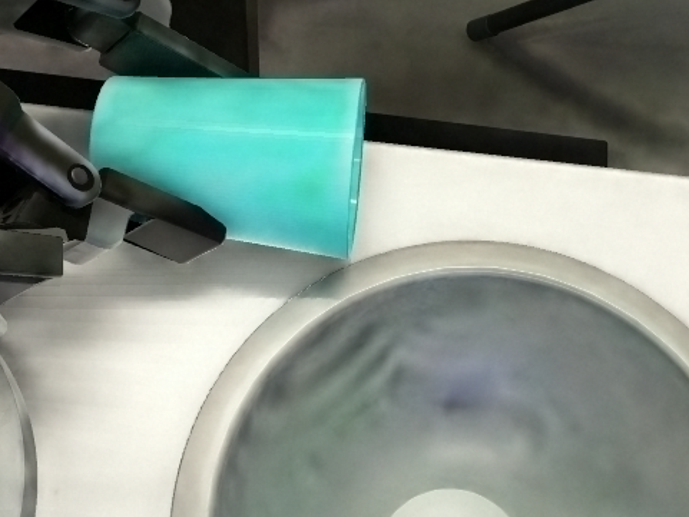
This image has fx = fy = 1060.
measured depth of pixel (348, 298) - 29.3 centimetres
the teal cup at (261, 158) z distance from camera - 26.6 centimetres
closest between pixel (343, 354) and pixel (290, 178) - pixel (290, 178)
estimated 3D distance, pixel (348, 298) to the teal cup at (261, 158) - 5.0 centimetres
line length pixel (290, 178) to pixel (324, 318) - 4.5 centimetres
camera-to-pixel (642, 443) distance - 31.5 centimetres
